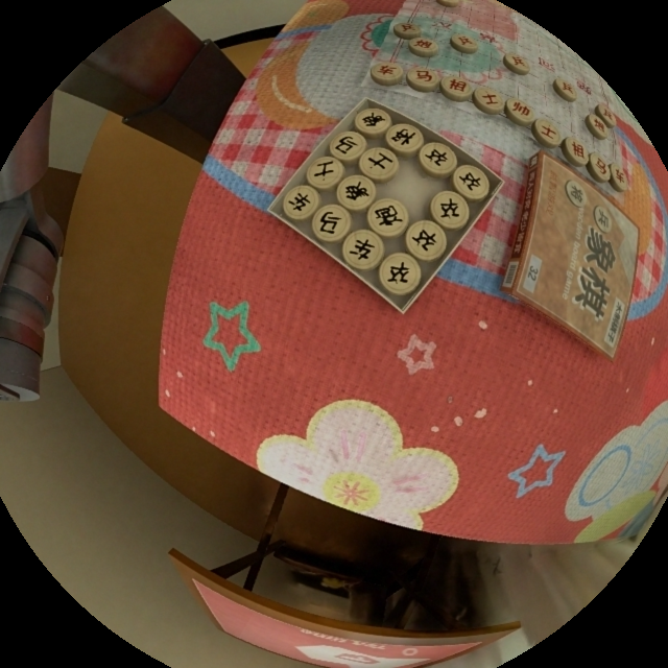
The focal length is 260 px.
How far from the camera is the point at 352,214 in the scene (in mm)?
169

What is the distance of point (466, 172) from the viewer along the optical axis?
135 millimetres

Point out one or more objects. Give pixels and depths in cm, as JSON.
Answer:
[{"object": "cardboard box", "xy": [572, 266], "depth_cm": 12.0}, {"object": "side table", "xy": [233, 603], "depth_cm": 34.3}]

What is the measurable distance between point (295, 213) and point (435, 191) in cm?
10.2

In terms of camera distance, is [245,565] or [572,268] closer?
[572,268]

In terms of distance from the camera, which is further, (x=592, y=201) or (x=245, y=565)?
(x=245, y=565)

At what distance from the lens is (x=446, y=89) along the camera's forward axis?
12.2cm

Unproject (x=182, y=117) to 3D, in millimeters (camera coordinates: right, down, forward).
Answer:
(-232, -331, 240)

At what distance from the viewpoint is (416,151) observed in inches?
5.63

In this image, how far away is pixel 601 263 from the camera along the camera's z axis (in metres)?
0.111

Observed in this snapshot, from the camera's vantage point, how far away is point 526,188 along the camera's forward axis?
132 millimetres

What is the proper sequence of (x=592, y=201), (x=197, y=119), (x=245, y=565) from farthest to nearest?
(x=245, y=565) > (x=197, y=119) > (x=592, y=201)

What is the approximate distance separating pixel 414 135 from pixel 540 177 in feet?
0.318

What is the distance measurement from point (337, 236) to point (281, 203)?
53 mm

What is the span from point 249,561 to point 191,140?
1247mm

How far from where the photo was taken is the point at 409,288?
0.158 meters

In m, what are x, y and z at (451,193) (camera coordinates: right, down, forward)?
(0.078, -0.094, 0.140)

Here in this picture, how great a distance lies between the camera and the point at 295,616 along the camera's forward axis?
0.969ft
